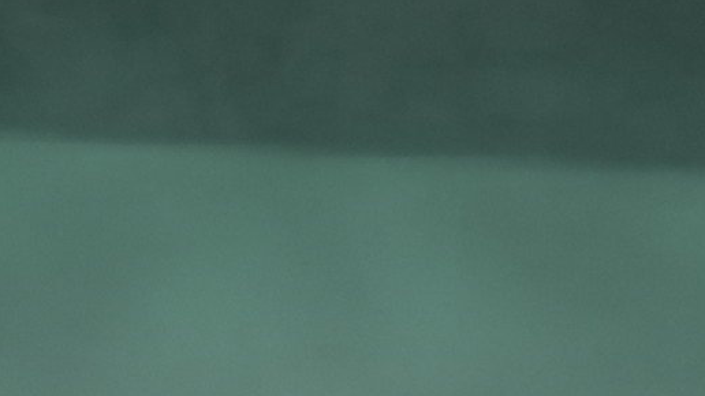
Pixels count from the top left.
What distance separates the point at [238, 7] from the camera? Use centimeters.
93.6
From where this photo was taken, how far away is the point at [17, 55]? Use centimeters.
93.5
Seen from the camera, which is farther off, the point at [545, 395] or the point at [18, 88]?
point at [18, 88]
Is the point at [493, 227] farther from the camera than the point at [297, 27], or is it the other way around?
point at [297, 27]
